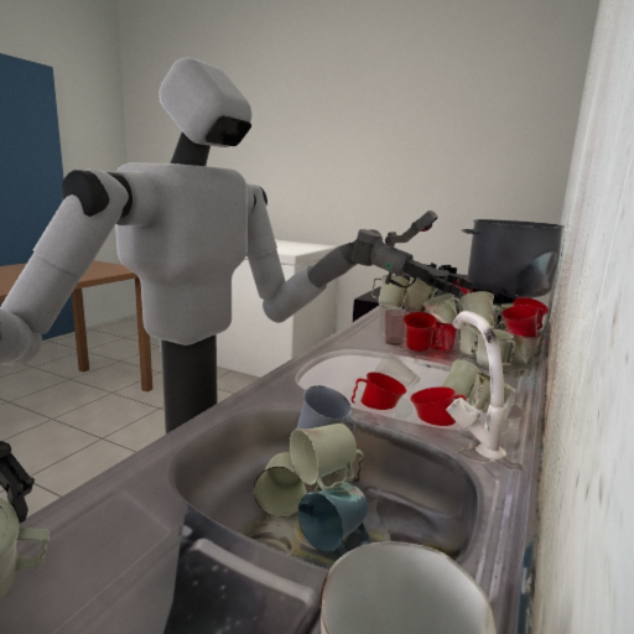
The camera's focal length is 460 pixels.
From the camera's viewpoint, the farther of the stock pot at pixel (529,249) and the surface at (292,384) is the stock pot at pixel (529,249).
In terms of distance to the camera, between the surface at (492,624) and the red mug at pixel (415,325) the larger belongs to the red mug at pixel (415,325).
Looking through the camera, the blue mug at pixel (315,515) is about 0.736 metres away.
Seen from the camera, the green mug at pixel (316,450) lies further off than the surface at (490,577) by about 0.179 metres.
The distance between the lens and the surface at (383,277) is 1.370 metres.
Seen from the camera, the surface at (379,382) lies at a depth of 1.009 metres.
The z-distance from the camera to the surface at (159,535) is 0.569 metres.
